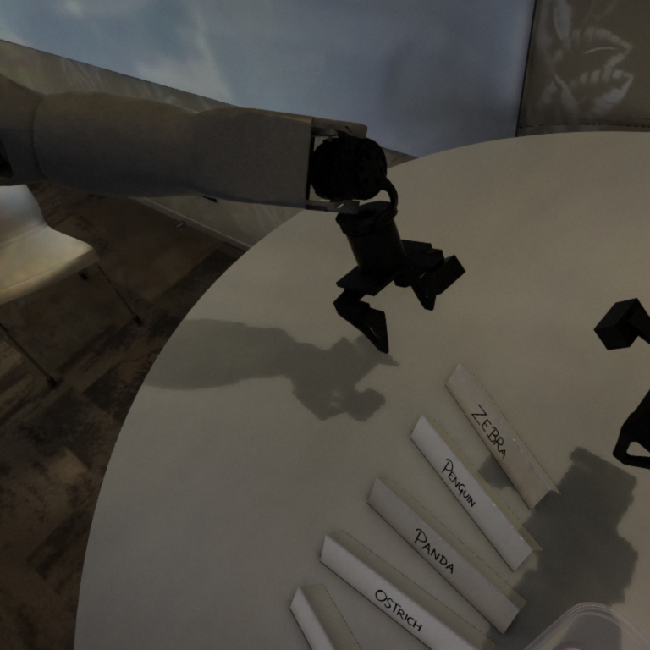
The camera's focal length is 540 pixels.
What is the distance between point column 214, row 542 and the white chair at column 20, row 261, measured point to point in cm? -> 184.2 cm
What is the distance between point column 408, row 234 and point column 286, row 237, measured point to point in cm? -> 23.1 cm
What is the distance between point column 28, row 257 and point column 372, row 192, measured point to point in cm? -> 195.1 cm
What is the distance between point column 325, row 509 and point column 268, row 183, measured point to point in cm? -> 40.0 cm
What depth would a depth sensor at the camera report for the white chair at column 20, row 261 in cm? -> 209.5 cm
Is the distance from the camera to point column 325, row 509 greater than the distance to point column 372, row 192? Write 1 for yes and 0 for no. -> 1
